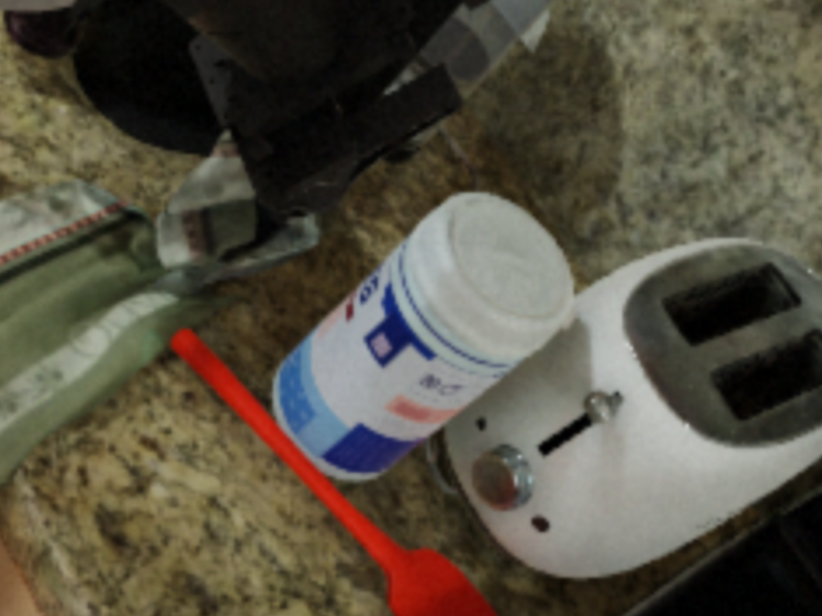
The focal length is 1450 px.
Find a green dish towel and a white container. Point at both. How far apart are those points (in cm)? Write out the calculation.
Green dish towel: at (43, 344), depth ≈ 93.5 cm
White container: at (393, 400), depth ≈ 92.8 cm
Gap across the image ≈ 22.8 cm
Depth gap = 93.5 - 92.8 = 0.7 cm
Distance = sqrt(gap across the image^2 + depth gap^2) = sqrt(22.8^2 + 0.7^2) = 22.8 cm
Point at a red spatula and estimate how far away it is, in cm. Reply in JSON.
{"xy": [438, 610], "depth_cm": 97.1}
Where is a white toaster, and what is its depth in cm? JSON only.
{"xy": [704, 358], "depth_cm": 95.8}
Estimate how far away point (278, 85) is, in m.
0.64
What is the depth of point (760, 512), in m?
1.20
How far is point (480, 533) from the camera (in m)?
1.04
